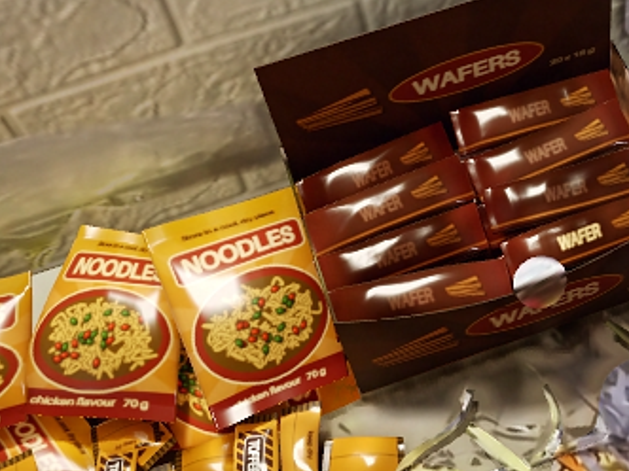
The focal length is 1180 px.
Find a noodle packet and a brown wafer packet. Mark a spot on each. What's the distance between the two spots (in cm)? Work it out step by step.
Noodle packet: pixel (86, 320), depth ≈ 69.1 cm
Brown wafer packet: pixel (323, 195), depth ≈ 71.7 cm
Difference in the image plane ≈ 15.4 cm
Depth difference = 71.7 − 69.1 = 2.6 cm
Distance = √(difference in the image plane² + depth difference²) = √(15.4² + 2.6²) = 15.6 cm
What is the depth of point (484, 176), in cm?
71.4
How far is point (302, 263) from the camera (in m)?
0.709
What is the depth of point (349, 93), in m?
0.694
